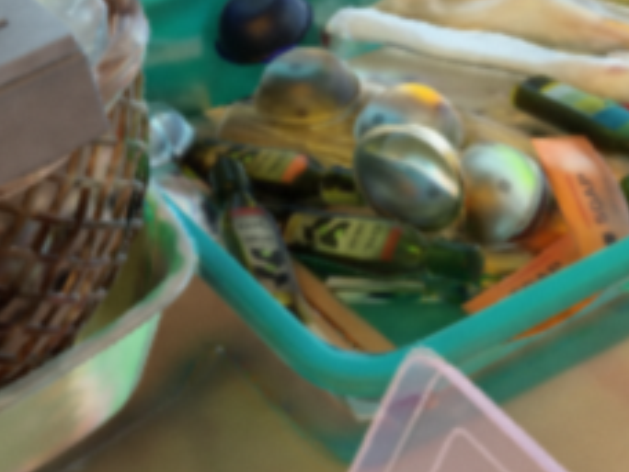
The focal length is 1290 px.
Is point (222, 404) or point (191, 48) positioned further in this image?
point (191, 48)

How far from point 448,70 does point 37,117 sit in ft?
1.63

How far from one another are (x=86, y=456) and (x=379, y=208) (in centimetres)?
17.8

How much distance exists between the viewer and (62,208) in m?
0.47

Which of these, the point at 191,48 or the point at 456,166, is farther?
the point at 191,48

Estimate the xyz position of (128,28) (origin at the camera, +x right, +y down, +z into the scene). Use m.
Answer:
(-0.070, -0.078, 0.493)

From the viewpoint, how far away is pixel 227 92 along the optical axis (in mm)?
744

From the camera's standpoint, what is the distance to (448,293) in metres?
0.63

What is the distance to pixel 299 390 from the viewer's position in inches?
23.13

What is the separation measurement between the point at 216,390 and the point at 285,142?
0.528 ft

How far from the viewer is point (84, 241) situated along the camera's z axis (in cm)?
48.7

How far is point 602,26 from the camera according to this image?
2.385 ft

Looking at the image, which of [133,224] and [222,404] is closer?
[133,224]

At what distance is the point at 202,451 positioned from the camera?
0.56 m

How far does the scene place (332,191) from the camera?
2.066 feet

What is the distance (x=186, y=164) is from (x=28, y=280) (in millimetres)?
231

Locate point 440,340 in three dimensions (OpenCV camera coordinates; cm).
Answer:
(4.8, 4.1, 49.7)
